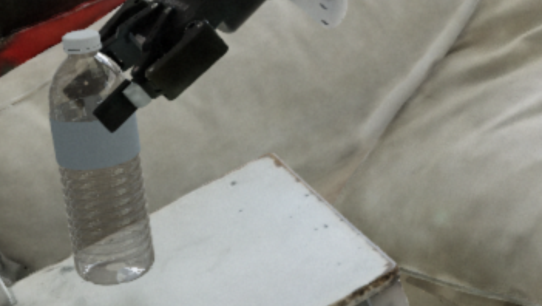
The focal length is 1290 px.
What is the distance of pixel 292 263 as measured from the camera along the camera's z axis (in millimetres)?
990

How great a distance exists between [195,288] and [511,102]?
0.410 meters

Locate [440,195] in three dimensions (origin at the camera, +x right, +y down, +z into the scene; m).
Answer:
(0.161, 0.040, 1.226)

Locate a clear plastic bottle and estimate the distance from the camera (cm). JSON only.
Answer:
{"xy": [111, 251], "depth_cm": 98.8}

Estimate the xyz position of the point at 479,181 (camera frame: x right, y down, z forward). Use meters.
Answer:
(0.194, 0.027, 1.204)

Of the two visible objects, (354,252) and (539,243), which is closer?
(354,252)

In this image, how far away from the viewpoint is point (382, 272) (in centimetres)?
92.9

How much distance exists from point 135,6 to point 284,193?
202 mm

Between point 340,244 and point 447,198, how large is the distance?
10.21 inches

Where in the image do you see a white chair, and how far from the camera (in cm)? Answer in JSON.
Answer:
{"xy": [261, 248], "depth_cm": 102.8}

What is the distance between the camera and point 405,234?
124.8cm

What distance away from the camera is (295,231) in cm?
103.2

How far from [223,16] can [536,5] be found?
455mm

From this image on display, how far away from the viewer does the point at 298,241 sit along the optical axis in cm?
101.5

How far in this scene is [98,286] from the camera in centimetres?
106.5

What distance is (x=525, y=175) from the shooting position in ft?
3.866

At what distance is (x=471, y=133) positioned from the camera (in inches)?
49.13
